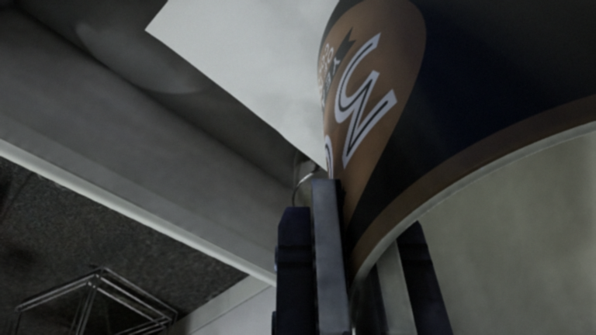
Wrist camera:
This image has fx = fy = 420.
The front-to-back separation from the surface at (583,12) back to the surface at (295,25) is 11.5 centimetres.
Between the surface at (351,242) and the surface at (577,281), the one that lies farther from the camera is the surface at (577,281).
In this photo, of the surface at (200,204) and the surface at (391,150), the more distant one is the surface at (200,204).
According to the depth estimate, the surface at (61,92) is 35.3 centimetres from the camera.
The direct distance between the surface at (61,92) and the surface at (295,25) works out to 25.8 centimetres.
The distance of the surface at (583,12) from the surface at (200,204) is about 36.5 centimetres.
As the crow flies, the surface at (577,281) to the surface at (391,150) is 8.6 centimetres.
